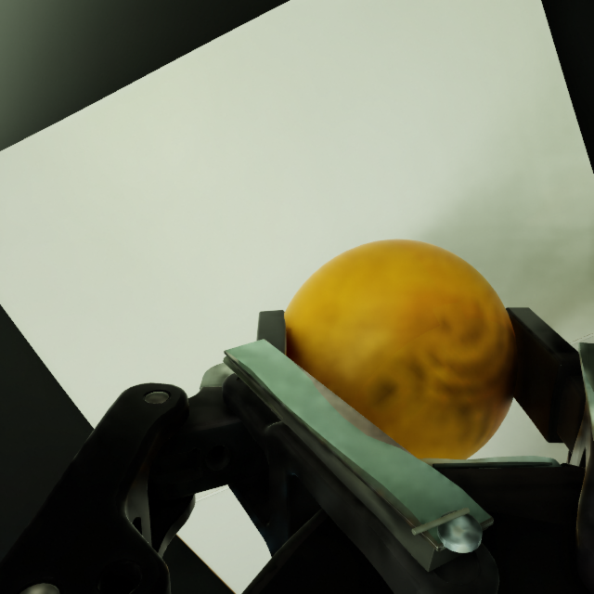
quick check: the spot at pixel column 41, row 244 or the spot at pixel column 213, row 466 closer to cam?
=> the spot at pixel column 213, row 466
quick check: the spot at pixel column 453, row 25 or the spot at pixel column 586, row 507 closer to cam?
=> the spot at pixel column 586, row 507
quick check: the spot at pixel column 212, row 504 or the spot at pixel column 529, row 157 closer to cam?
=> the spot at pixel column 529, row 157
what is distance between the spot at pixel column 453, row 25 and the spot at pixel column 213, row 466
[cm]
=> around 17.9 cm
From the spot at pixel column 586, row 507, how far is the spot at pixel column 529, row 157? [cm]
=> around 17.8 cm
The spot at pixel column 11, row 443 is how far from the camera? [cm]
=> around 31.0 cm
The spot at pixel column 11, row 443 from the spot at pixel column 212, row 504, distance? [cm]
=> around 11.8 cm
